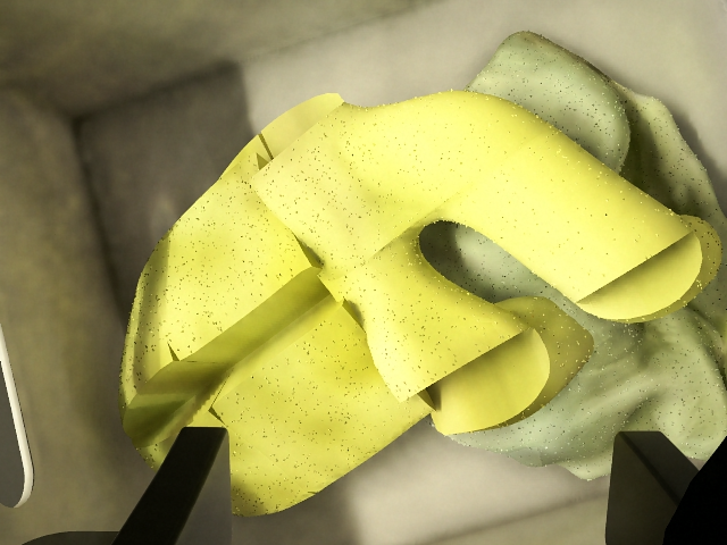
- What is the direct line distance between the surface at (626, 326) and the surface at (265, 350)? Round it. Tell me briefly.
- Around 16 centimetres, point to point.
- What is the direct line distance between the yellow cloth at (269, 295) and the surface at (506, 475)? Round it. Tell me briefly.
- Around 16 centimetres, point to point.
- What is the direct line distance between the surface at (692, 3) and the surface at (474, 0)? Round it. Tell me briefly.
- Around 11 centimetres, point to point.
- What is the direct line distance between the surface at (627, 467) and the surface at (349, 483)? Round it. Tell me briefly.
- Around 27 centimetres, point to point.
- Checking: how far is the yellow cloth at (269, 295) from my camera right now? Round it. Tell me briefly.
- Maybe 27 centimetres.
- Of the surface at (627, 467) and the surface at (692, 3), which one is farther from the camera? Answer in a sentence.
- I'd go with the surface at (692, 3).
